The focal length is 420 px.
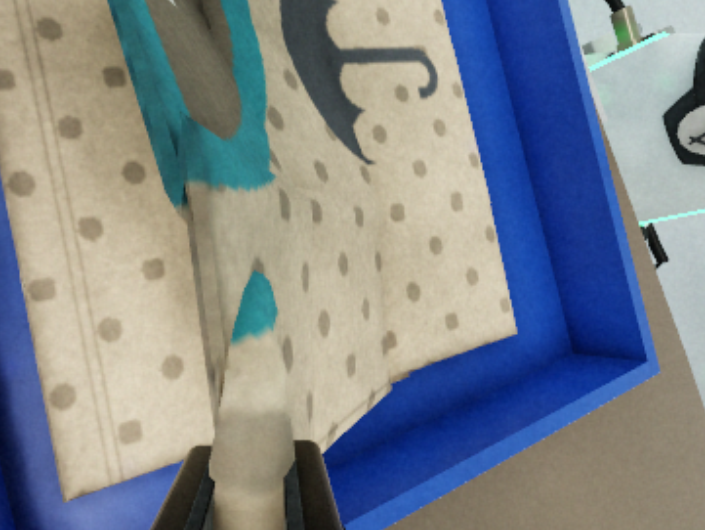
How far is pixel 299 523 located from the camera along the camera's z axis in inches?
1.74

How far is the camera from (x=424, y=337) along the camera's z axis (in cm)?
19.7

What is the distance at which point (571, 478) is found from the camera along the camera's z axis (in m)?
0.259

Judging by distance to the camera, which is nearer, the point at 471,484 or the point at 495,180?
the point at 471,484

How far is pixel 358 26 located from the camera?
193 mm

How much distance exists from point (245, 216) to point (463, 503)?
20.2cm

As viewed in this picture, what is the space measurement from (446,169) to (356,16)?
82mm

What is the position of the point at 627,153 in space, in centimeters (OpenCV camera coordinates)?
(20.8, -8.8, 37.8)

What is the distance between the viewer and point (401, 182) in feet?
0.648

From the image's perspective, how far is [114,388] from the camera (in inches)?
5.08

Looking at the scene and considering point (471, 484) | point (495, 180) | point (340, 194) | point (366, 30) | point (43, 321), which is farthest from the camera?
point (495, 180)

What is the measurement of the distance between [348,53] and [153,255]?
4.88 inches

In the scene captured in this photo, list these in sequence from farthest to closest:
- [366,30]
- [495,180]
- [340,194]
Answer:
1. [495,180]
2. [366,30]
3. [340,194]

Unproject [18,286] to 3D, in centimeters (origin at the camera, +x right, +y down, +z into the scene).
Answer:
(-11.2, 0.7, 11.9)

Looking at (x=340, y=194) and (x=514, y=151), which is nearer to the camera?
(x=340, y=194)

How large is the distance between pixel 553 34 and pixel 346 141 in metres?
0.130

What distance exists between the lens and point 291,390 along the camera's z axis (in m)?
0.097

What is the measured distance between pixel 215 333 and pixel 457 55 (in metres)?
0.225

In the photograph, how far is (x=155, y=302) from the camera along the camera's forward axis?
0.139 metres

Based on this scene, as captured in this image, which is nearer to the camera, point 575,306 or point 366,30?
point 366,30

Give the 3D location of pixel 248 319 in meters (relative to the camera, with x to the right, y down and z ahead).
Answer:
(-0.019, 0.010, 0.073)

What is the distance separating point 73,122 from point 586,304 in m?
0.258

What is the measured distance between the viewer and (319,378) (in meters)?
0.128
